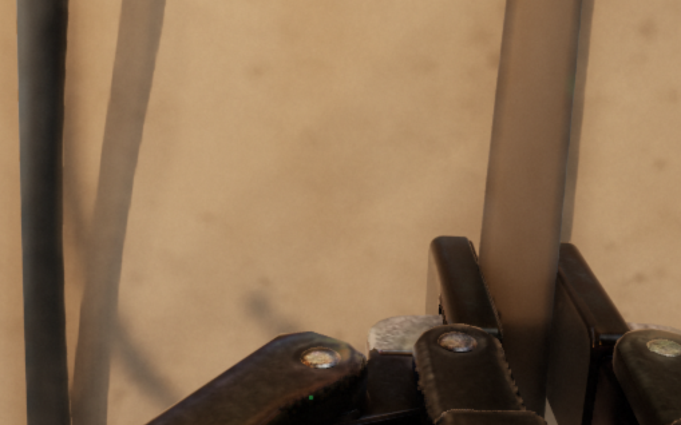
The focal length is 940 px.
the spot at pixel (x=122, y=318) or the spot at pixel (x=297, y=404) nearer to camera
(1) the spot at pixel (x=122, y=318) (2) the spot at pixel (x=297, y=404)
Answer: 2
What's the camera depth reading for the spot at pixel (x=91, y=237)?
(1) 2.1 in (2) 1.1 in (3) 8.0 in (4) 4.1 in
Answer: 3
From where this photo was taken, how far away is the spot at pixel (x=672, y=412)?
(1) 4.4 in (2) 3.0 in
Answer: 1
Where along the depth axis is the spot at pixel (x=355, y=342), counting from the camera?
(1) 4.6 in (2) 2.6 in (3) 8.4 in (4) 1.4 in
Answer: 3
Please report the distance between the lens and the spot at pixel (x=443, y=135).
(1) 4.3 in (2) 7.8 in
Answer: 2
